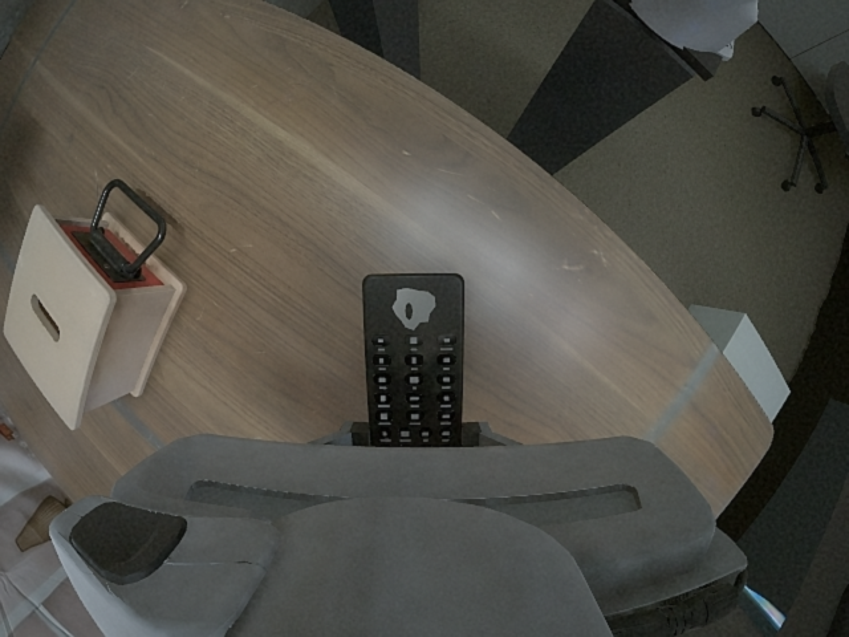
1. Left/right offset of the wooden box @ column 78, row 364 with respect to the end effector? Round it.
Left: 28 cm
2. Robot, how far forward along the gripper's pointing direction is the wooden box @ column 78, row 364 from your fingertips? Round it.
Roughly 2 cm
